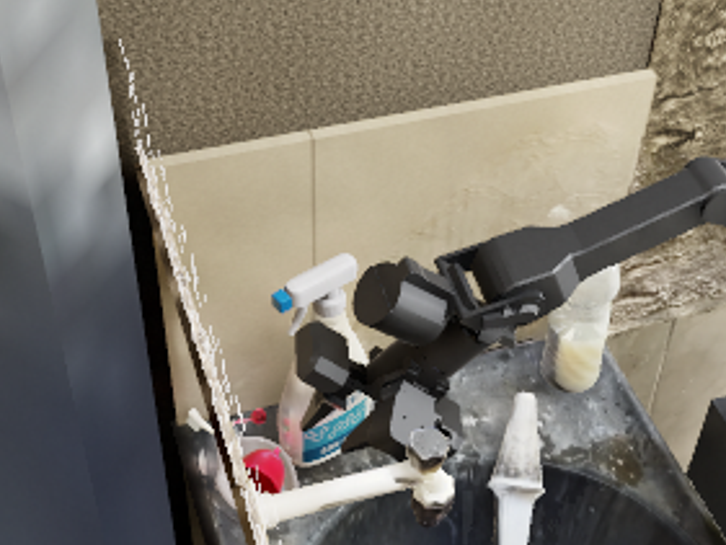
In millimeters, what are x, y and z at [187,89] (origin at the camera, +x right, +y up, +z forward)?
(-149, 156, 1075)

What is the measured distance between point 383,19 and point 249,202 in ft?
0.69

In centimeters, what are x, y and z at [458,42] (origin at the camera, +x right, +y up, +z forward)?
(8.6, 20.8, 113.3)

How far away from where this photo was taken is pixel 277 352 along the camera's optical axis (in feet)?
4.30

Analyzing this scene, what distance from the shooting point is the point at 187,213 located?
44.99 inches

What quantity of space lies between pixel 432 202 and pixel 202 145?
24.3 centimetres

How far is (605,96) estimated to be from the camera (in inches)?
47.69

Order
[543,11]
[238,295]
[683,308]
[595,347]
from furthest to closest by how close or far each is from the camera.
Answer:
1. [683,308]
2. [595,347]
3. [238,295]
4. [543,11]

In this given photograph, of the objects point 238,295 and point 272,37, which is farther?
point 238,295

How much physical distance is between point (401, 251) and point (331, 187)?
12.7cm

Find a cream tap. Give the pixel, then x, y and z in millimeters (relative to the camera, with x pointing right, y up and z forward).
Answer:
(435, 494), at (55, -170, 957)

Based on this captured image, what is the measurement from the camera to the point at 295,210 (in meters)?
1.18

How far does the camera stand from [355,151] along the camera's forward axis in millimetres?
1156

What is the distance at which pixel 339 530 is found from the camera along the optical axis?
1290 mm

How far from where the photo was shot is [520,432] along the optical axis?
4.276ft

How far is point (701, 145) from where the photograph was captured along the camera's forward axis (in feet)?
4.33

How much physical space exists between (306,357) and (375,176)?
0.655 ft

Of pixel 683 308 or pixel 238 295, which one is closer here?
pixel 238 295
